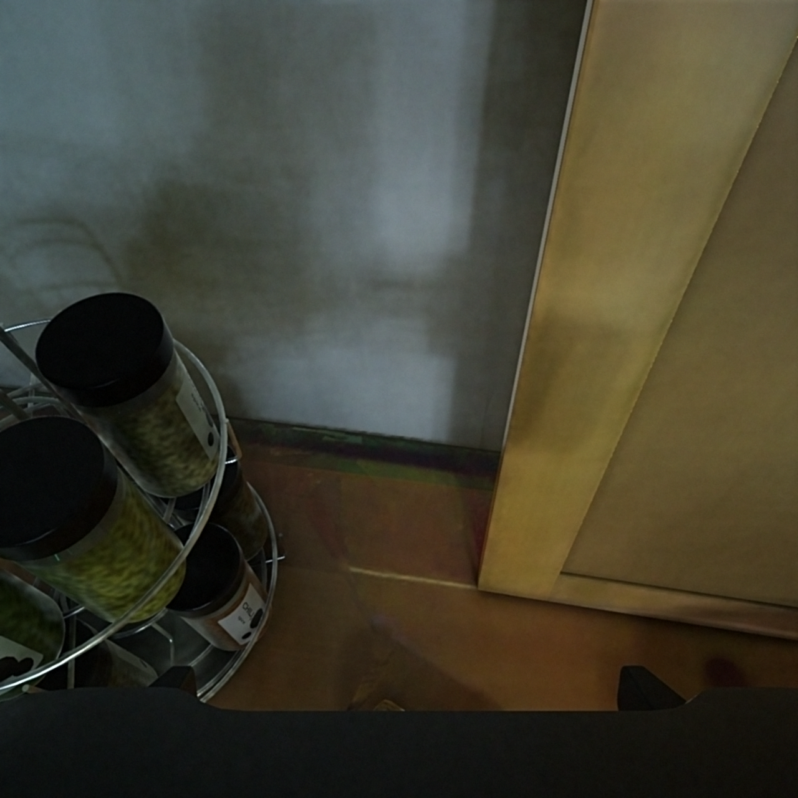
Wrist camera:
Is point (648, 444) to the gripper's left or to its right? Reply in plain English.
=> Relative to the end effector, point (648, 444) falls on the right.
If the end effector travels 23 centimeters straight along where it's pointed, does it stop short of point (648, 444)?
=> nope
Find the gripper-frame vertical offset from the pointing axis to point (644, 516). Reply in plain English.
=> The gripper's vertical error to point (644, 516), expressed in its own frame, is 50 millimeters down.
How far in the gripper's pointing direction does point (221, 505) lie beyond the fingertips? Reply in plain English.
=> The gripper's remaining advance to be level with point (221, 505) is 193 millimeters.
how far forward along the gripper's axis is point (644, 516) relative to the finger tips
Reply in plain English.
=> The forward distance from the fingertips along the approach axis to point (644, 516) is 164 millimeters.
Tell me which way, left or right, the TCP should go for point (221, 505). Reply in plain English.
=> To grasp point (221, 505), the jaws have to slide left.
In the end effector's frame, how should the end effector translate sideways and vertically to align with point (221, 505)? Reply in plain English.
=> The alignment correction needed for point (221, 505) in the gripper's own frame is 96 millimeters to the left and 59 millimeters down.
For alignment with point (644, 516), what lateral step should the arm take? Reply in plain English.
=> The lateral shift required before the jaws line up with point (644, 516) is 117 millimeters to the right.
